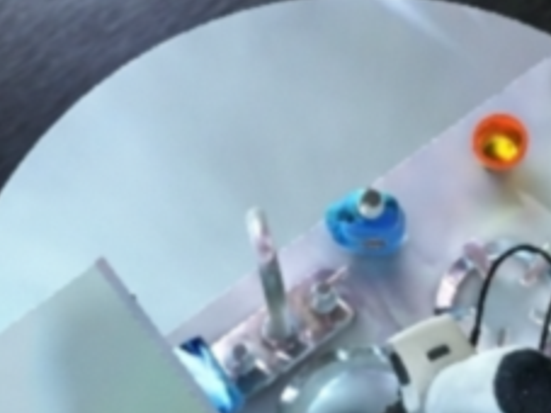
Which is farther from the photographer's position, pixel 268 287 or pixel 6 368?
pixel 268 287

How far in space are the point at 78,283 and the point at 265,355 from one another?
0.385 metres

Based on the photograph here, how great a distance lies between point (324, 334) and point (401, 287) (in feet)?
0.301

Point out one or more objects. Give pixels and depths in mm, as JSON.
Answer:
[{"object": "small orange yellow cup", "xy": [503, 144], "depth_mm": 2189}]

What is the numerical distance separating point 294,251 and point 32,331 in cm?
45.9

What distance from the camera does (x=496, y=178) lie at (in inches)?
85.86

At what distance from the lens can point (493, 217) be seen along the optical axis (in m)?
2.169

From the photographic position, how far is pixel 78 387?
1.750 m

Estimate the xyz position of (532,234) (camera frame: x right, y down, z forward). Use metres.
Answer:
(0.251, 0.027, 2.163)

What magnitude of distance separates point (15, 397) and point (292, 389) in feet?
1.434

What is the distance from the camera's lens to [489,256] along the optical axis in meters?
2.147

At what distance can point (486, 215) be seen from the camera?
217.0cm

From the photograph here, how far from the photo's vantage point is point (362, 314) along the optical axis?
214.6cm

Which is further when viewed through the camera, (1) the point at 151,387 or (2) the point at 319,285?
(2) the point at 319,285

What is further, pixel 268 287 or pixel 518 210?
pixel 518 210

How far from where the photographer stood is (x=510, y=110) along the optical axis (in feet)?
7.221

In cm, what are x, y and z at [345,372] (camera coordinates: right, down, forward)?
(6.9, 16.3, 215.7)

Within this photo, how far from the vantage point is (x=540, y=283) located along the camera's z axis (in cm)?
214.8
